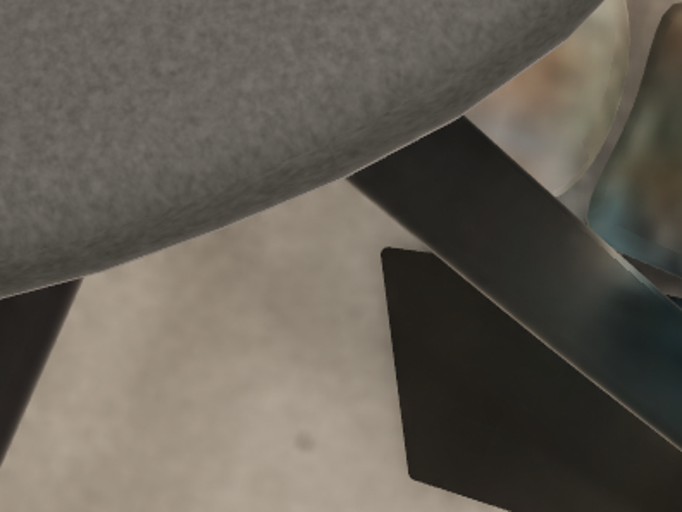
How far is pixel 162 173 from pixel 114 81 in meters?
0.029

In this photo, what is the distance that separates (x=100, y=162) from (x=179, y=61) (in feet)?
0.118

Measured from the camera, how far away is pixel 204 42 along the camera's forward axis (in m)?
0.939

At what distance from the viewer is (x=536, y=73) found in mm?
1443

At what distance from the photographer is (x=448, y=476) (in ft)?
4.678

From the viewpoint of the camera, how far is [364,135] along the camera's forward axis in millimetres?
944

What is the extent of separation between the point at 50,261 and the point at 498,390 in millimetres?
510

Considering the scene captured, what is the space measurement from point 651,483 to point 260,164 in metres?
0.513

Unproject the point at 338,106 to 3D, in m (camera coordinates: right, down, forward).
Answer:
(-0.001, -0.042, 0.936)

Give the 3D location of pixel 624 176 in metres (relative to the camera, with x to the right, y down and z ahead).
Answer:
(0.120, -0.034, 1.427)

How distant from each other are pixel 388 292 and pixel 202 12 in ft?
1.702

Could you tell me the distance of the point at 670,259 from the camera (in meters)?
1.422

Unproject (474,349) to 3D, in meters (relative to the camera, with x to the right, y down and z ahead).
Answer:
(0.057, 0.040, 1.439)

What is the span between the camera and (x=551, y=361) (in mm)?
1433

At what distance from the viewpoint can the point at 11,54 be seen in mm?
946

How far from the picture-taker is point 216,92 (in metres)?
0.935

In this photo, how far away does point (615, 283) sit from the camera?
1.318m
